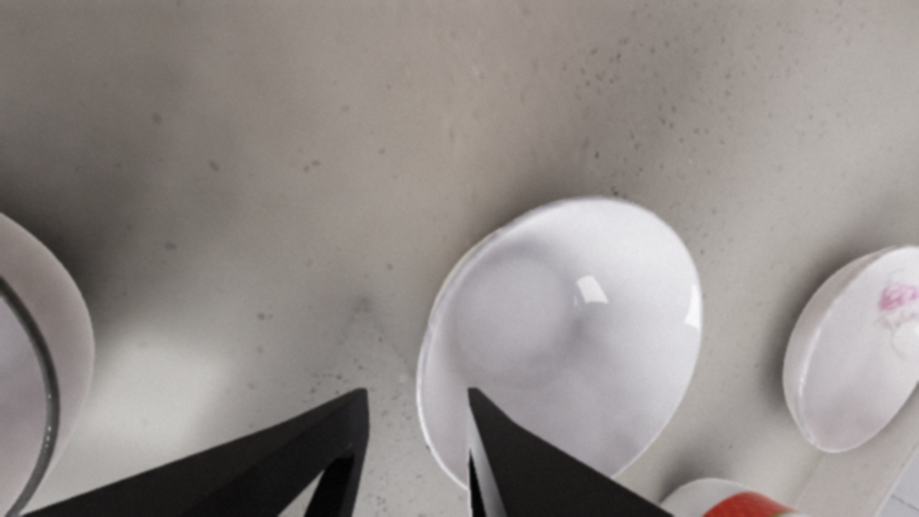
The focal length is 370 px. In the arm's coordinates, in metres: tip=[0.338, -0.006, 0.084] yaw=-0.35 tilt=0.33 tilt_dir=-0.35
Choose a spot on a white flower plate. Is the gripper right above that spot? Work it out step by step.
White flower plate: at (868, 308)
Going straight down, the gripper lands at: (384, 318)
Error right in the picture ~ 0.355 m
Error up in the picture ~ -0.036 m (measured in the arm's xy plane; from this camera angle, the point appears above the landing spot)
Picture right, in the arm's axes = (cos(yaw), sin(yaw)) = (cos(-0.35), sin(-0.35)) = (0.939, -0.343)
Picture up, in the arm's axes = (-sin(yaw), cos(yaw)) = (0.343, 0.939)
Move = error right * picture right + error up * picture up = 0.355 * (0.939, -0.343) + (-0.036) * (0.343, 0.939) = (0.321, -0.156) m
Goal = tip + move = (0.338, -0.006) + (0.321, -0.156) = (0.659, -0.162) m
Distance to move = sqrt(0.321**2 + (-0.156)**2) = 0.357 m
Lined up (within 0.02 m)? 0.357 >= 0.02, so no
